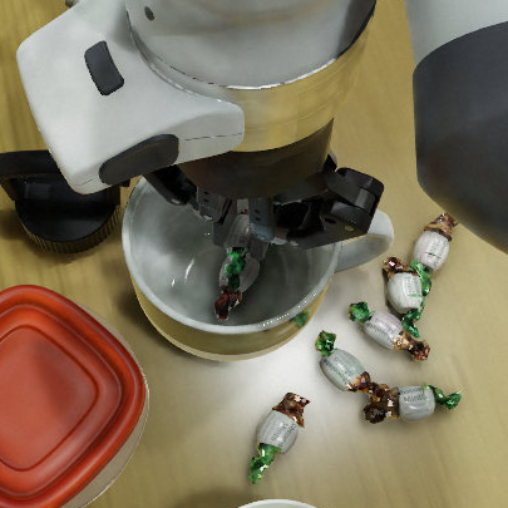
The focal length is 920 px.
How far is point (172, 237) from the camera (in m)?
0.59
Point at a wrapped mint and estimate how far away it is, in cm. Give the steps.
Position in the image: (233, 246)
Opposite edges: (235, 291), (239, 210)
Apparent span = √((239 − 235)² + (291 − 210)²) = 81 px
Physical span ≈ 4.8 cm
Distance = focal length × physical span ÷ apparent span = 920 × 4.8 ÷ 81 = 54.5 cm
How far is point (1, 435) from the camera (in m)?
0.49
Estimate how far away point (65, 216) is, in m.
0.59
